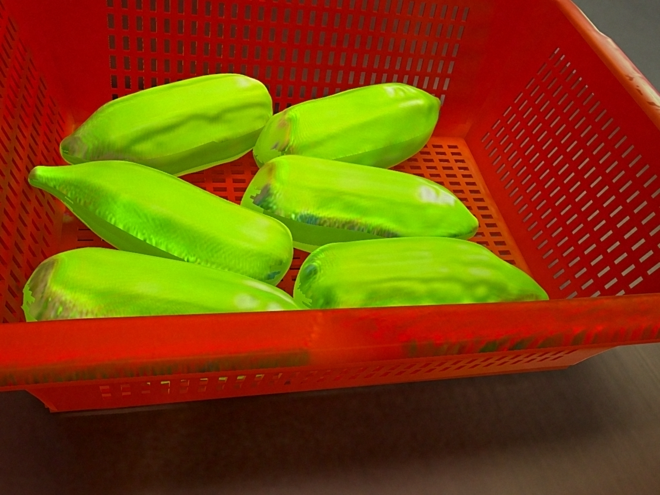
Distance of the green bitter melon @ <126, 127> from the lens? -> 306 mm
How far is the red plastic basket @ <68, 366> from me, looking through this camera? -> 158 mm
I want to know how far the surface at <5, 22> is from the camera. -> 289 mm
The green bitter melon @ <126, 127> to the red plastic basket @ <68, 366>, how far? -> 177 mm
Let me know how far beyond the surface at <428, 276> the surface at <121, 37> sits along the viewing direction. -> 64 mm
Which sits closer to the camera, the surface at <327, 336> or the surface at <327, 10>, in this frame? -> the surface at <327, 336>
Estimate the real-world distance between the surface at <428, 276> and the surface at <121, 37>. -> 217 mm
